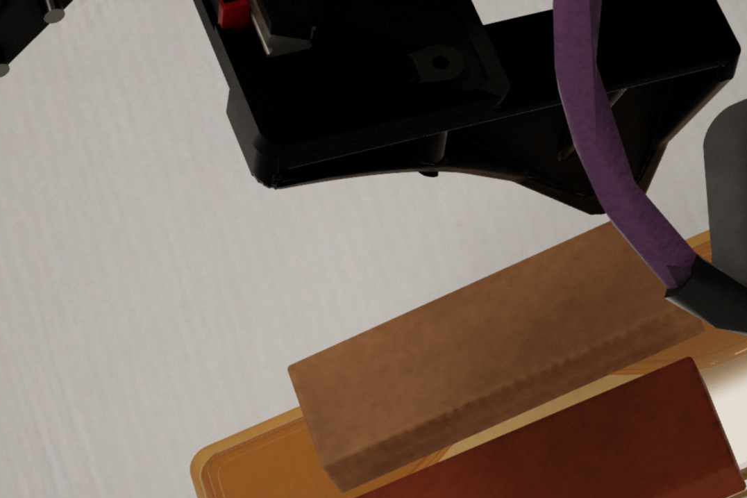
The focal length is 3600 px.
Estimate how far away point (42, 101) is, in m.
0.983
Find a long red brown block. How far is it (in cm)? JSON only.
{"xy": [659, 436], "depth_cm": 78.0}
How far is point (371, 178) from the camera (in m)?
0.938
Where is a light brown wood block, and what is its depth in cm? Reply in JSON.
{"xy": [574, 317], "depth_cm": 80.1}
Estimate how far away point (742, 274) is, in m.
0.582
